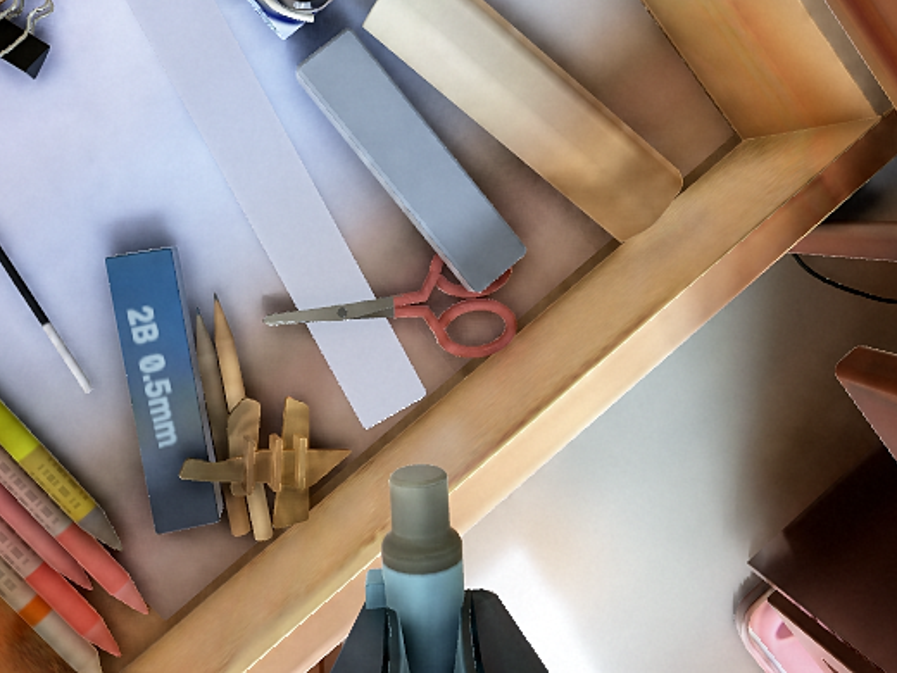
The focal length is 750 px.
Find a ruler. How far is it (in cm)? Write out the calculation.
Location: (226, 116)
Edges: (204, 141), (270, 105)
Apparent size = √((270 - 204)² + (141 - 105)²) = 75 px
Physical size ≈ 2.8 cm
Distance = focal length × physical size / apparent size = 750 × 2.8 / 75 = 28.0 cm
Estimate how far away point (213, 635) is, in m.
0.257
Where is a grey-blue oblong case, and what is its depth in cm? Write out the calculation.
Location: (388, 140)
Edges: (319, 48), (500, 274)
Apparent size = √((500 - 319)² + (274 - 48)²) = 290 px
Physical size ≈ 10.5 cm
Distance = focal length × physical size / apparent size = 750 × 10.5 / 290 = 27.2 cm
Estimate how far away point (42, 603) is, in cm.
27.5
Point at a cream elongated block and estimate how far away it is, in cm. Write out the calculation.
Location: (530, 90)
Edges: (494, 136), (555, 63)
Apparent size = √((555 - 494)² + (136 - 63)²) = 95 px
Physical size ≈ 3.3 cm
Distance = focal length × physical size / apparent size = 750 × 3.3 / 95 = 26.1 cm
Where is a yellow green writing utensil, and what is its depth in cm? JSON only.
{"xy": [52, 475], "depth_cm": 26.9}
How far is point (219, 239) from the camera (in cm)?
28.2
